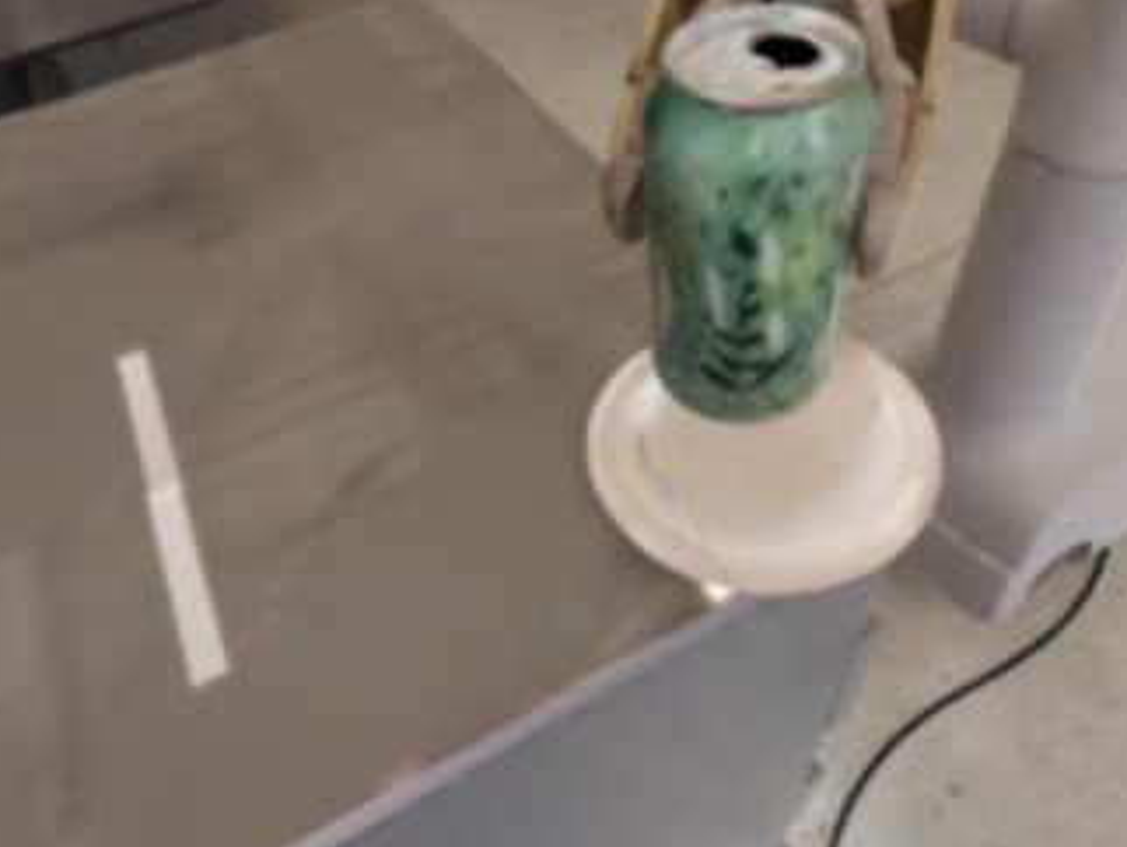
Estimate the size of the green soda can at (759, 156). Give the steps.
Actual size: about 12.9 cm
Opposite edges: (759, 4), (759, 423)
Size in the image = 423 - 4 = 419 px
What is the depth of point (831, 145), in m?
0.212
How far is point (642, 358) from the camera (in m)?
0.399
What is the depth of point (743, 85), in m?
0.216
